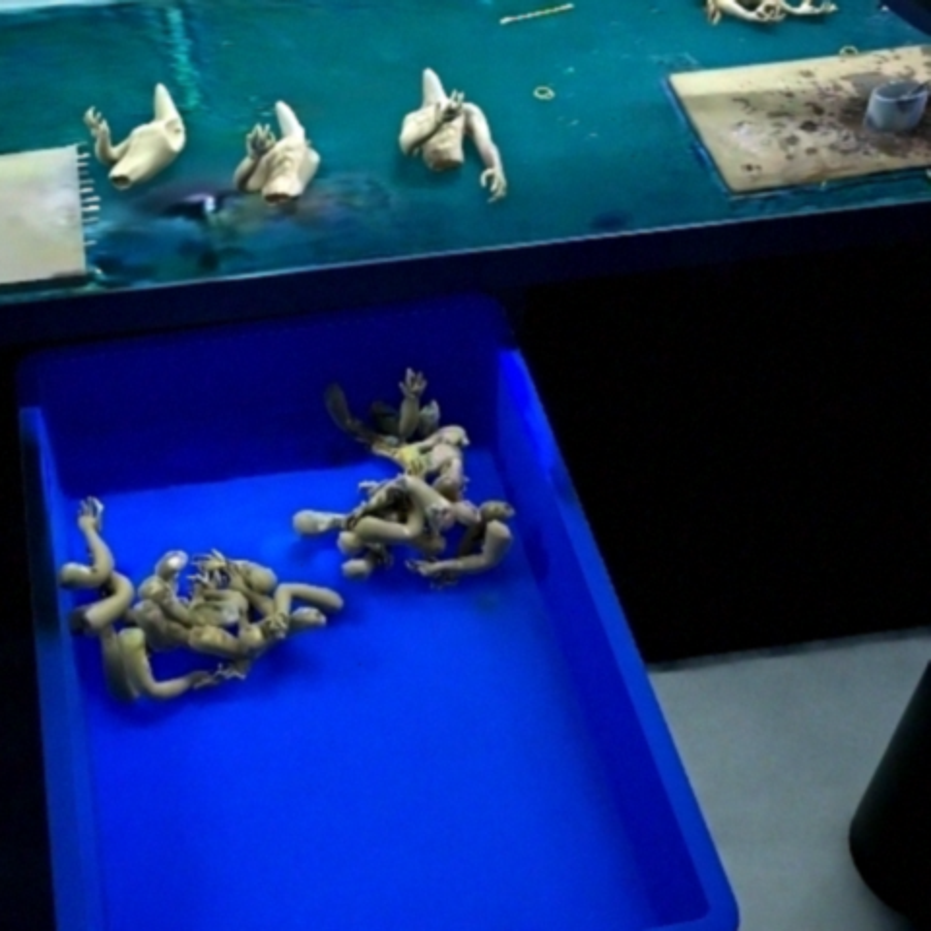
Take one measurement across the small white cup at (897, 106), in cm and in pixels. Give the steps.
True span ≈ 4.6 cm
Endpoints: (868, 106), (925, 106)
Span in pixels = 925 - 868 = 57 px
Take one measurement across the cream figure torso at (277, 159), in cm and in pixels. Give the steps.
True span ≈ 6.4 cm
Endpoints: (255, 193), (300, 126)
Span in pixels = sqrt((300 - 255)^2 + (193 - 126)^2) = 81 px
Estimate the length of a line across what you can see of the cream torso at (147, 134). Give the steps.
True span ≈ 7.2 cm
Endpoints: (95, 152), (182, 122)
Span in pixels = sqrt((182 - 95)^2 + (152 - 122)^2) = 92 px
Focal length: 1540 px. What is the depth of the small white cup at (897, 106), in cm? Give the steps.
Depth = focal length * true span / span in pixels = 1540 * 4.6 / 57 = 124.3 cm
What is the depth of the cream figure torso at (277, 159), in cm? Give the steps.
Depth = focal length * true span / span in pixels = 1540 * 6.4 / 81 = 121.7 cm
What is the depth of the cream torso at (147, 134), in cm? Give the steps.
Depth = focal length * true span / span in pixels = 1540 * 7.2 / 92 = 120.5 cm
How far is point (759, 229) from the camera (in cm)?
116.8
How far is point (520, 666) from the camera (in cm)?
109.6
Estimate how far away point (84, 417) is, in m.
1.24
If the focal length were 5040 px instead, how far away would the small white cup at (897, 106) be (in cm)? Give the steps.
Depth = focal length * true span / span in pixels = 5040 * 4.6 / 57 = 406.7 cm
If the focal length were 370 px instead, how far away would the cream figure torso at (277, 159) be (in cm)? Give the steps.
Depth = focal length * true span / span in pixels = 370 * 6.4 / 81 = 29.2 cm
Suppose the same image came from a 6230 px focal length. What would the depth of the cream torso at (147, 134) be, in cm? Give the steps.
Depth = focal length * true span / span in pixels = 6230 * 7.2 / 92 = 487.6 cm
